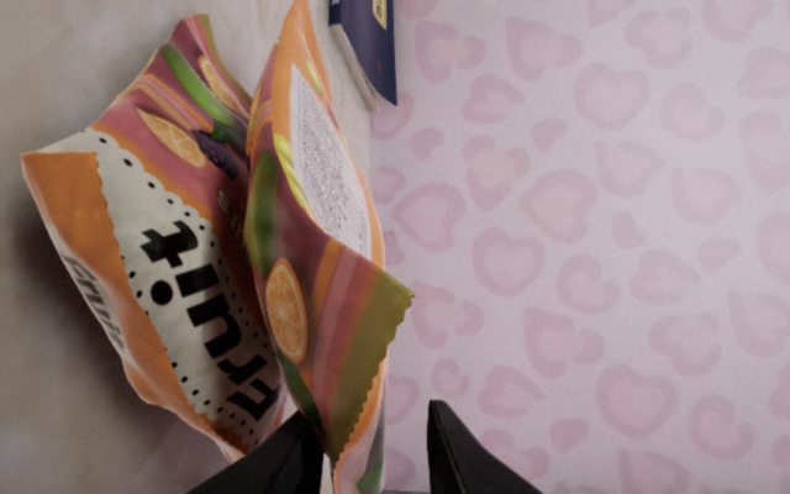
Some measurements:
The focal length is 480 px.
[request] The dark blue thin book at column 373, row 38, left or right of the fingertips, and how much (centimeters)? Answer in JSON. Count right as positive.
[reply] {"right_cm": -1.5}
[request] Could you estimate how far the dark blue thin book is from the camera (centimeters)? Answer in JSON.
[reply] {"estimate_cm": 45.8}
